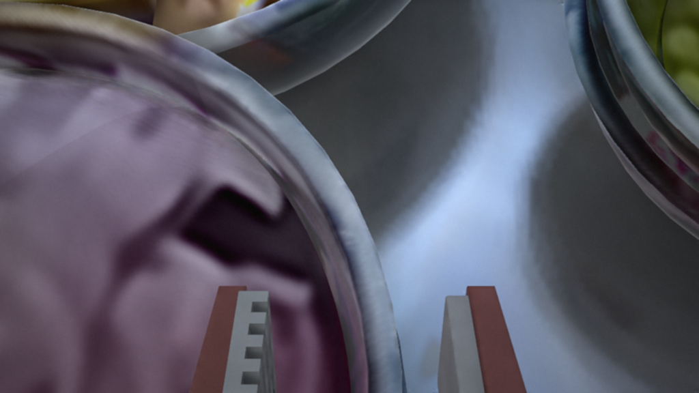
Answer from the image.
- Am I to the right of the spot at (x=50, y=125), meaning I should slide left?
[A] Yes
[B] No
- A
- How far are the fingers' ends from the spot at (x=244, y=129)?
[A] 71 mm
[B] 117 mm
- A
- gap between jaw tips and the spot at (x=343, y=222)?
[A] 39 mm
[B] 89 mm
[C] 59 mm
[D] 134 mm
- A
